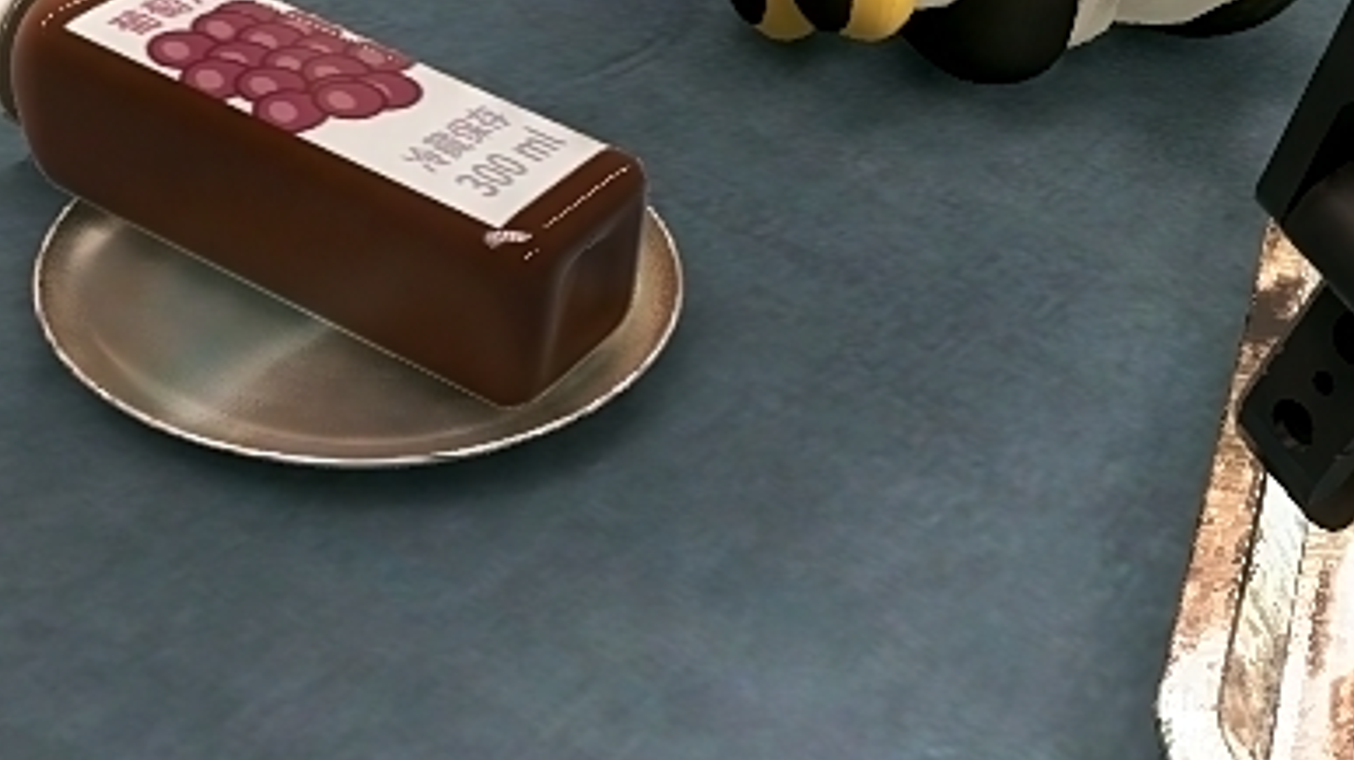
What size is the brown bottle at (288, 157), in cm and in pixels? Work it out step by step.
True span ≈ 15.0 cm
Opposite edges: (0, 29), (629, 309)
Apparent span = √((629 - 0)² + (309 - 29)²) = 689 px
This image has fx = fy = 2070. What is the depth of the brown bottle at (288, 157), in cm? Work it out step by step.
Depth = focal length · true span / apparent span = 2070 · 15.0 / 689 = 45.1 cm
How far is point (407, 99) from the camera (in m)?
0.43
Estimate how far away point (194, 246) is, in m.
0.45
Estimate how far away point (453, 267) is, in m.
0.41
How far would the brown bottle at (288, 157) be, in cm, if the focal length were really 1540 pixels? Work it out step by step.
Depth = focal length · true span / apparent span = 1540 · 15.0 / 689 = 33.5 cm
